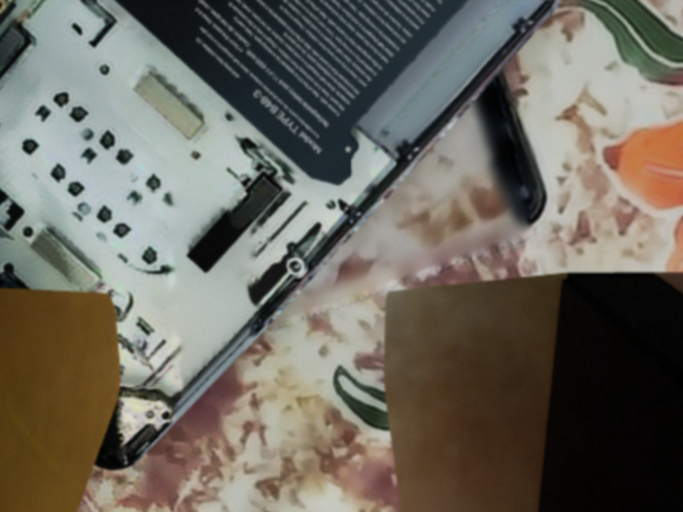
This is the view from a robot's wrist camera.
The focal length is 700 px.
<question>depth of the spot at <213, 193>
I need it in centimetres.</question>
<answer>22.1 centimeters</answer>
<question>If I drew a straight line from the spot at <15, 94> to the spot at <15, 365>, how long would it be in centimetres?</question>
<answer>18.2 centimeters</answer>
<question>distance from camera to the spot at <454, 22> in centimetres?</question>
<answer>21.8 centimeters</answer>
<question>Please report the distance between the lens and the spot at <153, 277>. I need it in centimetres.</question>
<answer>22.4 centimeters</answer>
